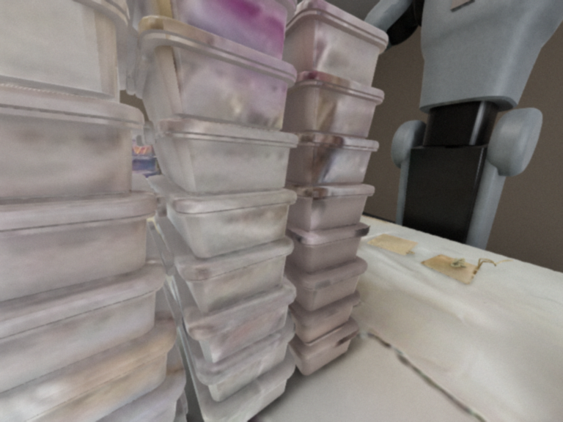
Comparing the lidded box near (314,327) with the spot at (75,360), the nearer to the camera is the spot at (75,360).
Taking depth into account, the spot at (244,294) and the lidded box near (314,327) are 3.0 inches apart.
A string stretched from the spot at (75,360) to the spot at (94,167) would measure 2.9 inches.
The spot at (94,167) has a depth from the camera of 2.7 inches.
